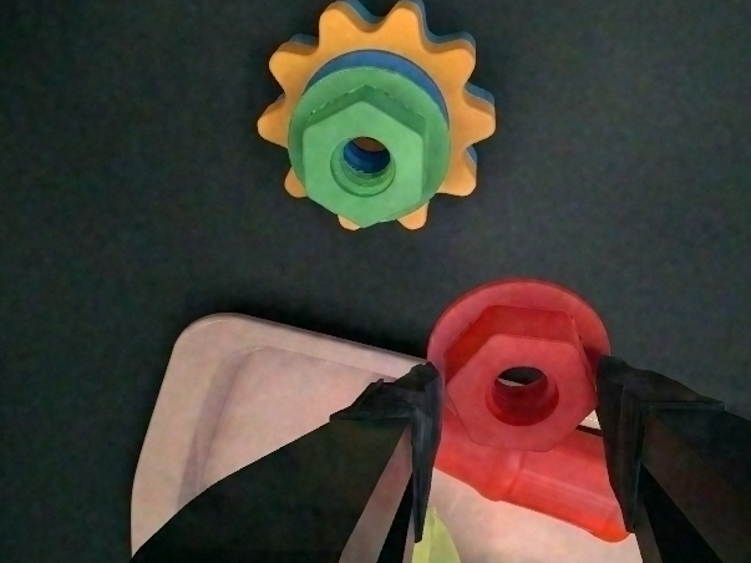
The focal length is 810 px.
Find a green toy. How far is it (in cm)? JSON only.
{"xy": [382, 193], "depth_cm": 16.4}
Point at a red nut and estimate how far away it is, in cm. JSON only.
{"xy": [547, 336], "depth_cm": 13.8}
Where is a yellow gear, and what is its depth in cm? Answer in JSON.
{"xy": [447, 74], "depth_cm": 17.8}
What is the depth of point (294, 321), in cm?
23.5
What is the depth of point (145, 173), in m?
0.21
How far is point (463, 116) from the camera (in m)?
0.18
